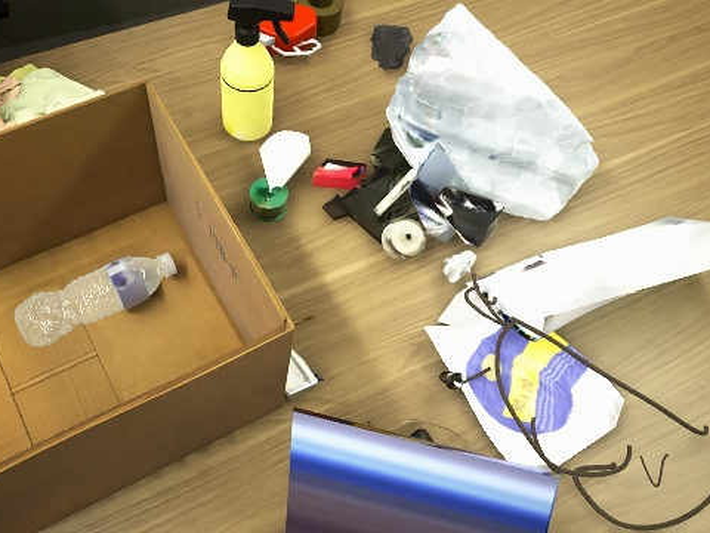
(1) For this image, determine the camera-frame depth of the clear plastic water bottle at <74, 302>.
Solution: 94.2 centimetres
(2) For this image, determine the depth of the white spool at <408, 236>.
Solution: 110.2 centimetres
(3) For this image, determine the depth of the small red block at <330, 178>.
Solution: 112.7 centimetres
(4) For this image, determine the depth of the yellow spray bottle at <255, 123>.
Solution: 113.4 centimetres
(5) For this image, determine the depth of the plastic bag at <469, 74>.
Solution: 99.7 centimetres
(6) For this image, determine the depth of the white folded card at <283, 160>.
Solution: 108.7 centimetres
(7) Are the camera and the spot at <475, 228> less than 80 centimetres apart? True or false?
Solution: false
